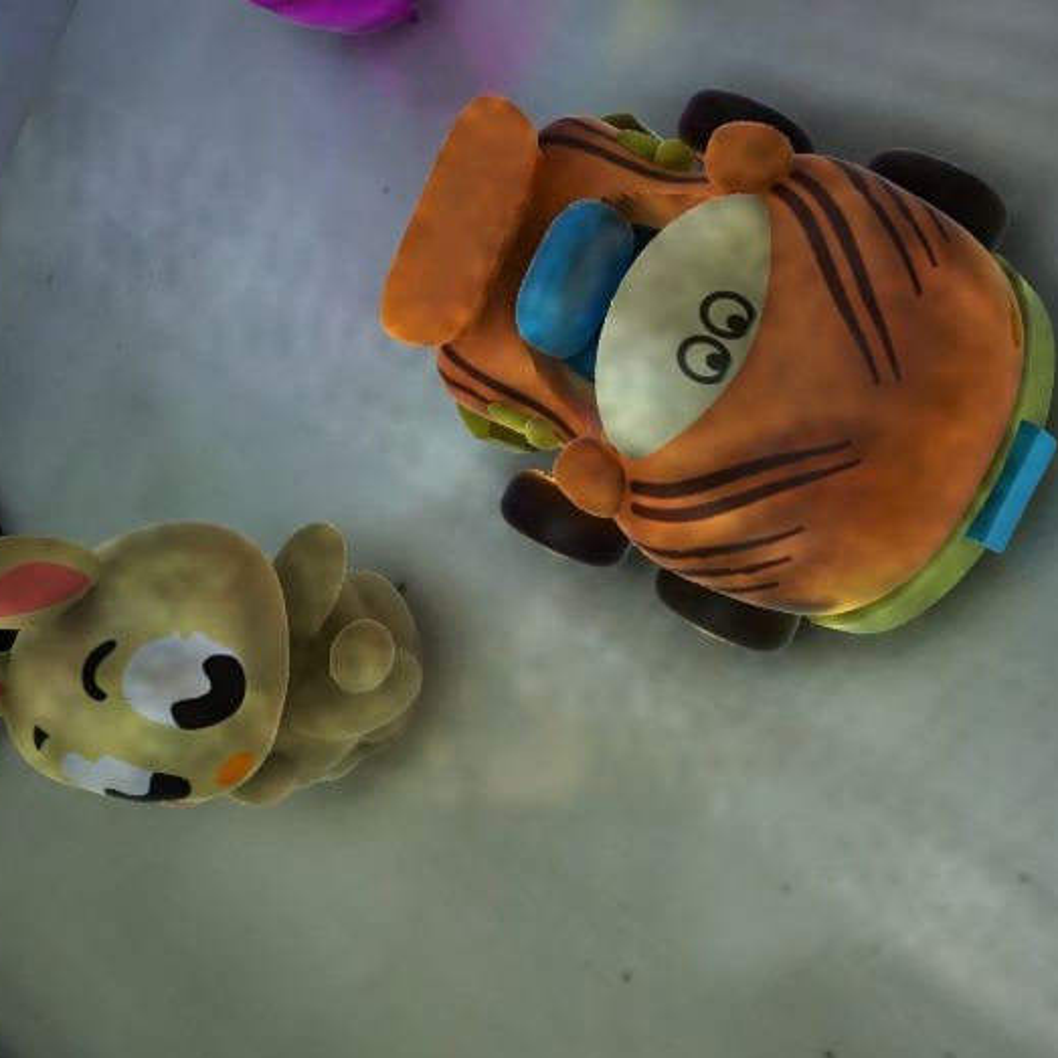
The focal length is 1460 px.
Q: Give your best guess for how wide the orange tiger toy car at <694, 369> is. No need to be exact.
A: 8 cm
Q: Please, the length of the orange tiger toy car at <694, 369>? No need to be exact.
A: 13 cm
